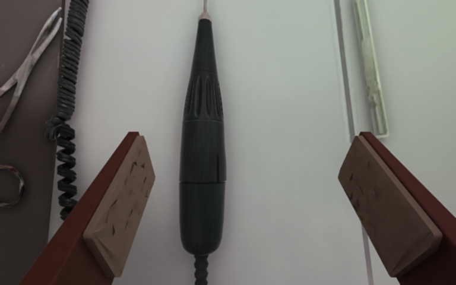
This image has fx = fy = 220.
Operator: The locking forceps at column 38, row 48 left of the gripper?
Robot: yes
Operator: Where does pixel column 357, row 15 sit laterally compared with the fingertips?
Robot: right 84 mm
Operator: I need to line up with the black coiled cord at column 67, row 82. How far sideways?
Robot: left 115 mm
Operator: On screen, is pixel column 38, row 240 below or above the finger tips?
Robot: below
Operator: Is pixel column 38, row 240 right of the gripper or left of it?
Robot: left
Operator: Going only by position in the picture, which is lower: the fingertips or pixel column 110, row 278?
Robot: pixel column 110, row 278
